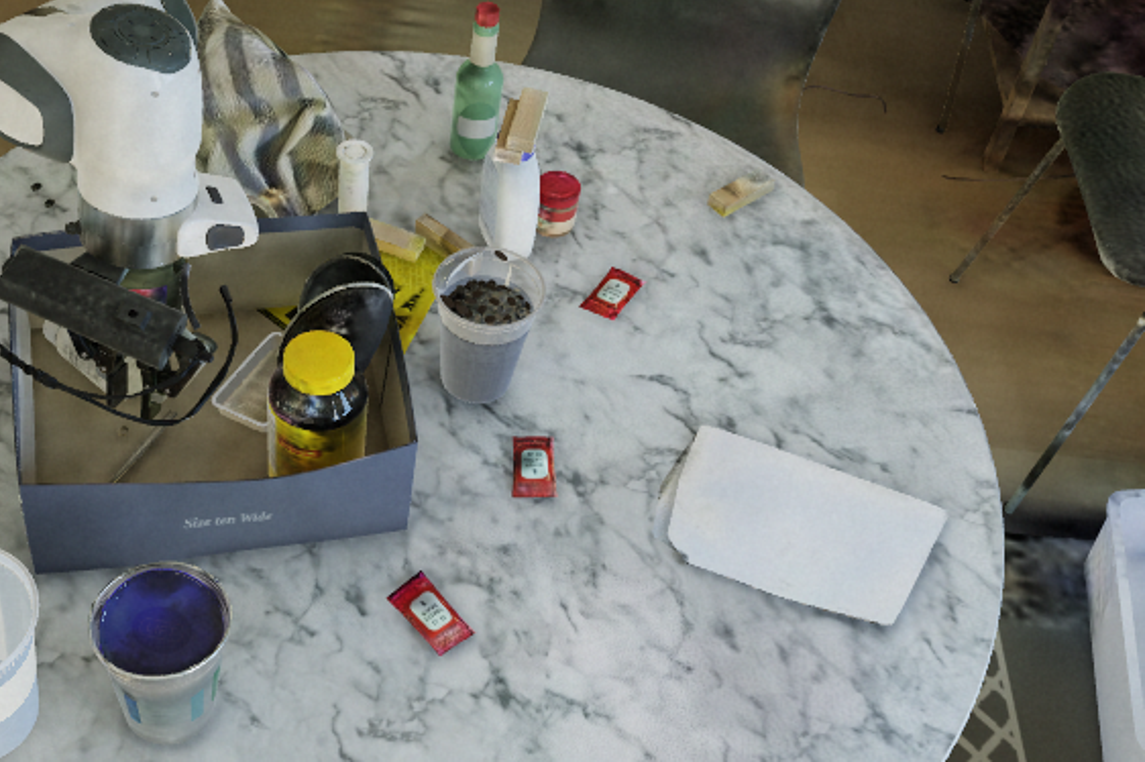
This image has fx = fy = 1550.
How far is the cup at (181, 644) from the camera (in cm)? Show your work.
Actual size ~ 9.6 cm
Edges: (110, 678), (232, 620)
Apparent size = sqrt((232 - 110)**2 + (678 - 620)**2) = 135 px
Depth = focal length * actual size / apparent size = 1550 * 9.6 / 135 = 110.2 cm
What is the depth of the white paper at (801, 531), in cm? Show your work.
Actual size ~ 22.9 cm
Edges: (662, 481), (918, 573)
Apparent size = sqrt((918 - 662)**2 + (573 - 481)**2) = 272 px
Depth = focal length * actual size / apparent size = 1550 * 22.9 / 272 = 130.5 cm
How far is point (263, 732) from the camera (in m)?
1.158
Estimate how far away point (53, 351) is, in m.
1.382
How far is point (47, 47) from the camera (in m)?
1.075
